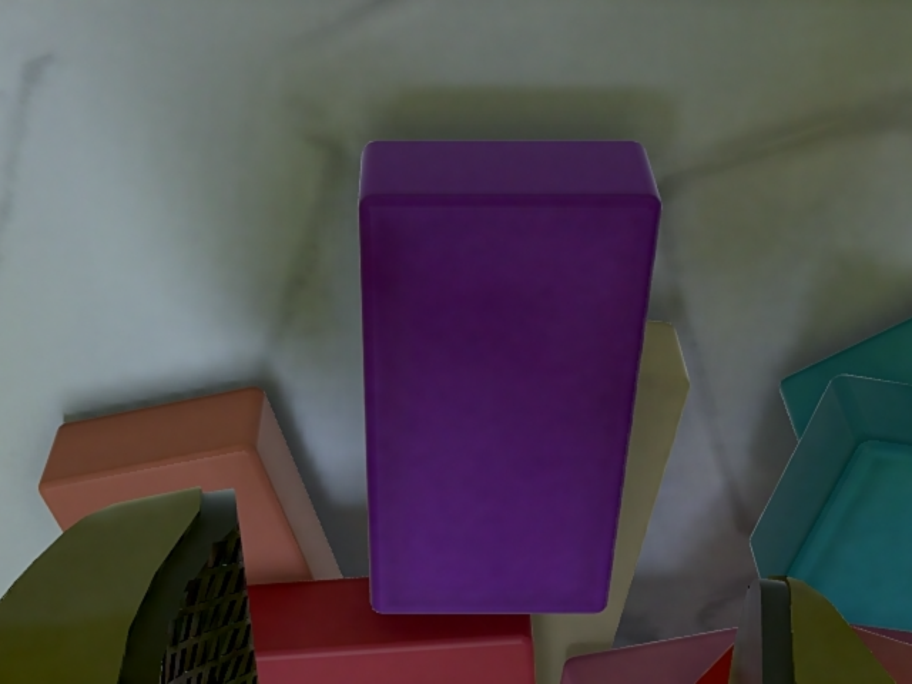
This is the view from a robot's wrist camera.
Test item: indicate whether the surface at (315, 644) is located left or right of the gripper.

left

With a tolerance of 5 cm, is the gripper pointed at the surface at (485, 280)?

yes

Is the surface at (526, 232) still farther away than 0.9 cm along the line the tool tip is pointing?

yes

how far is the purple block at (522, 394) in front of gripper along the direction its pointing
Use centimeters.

2.2

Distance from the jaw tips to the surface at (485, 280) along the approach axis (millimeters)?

22

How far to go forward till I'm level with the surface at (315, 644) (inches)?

0.9

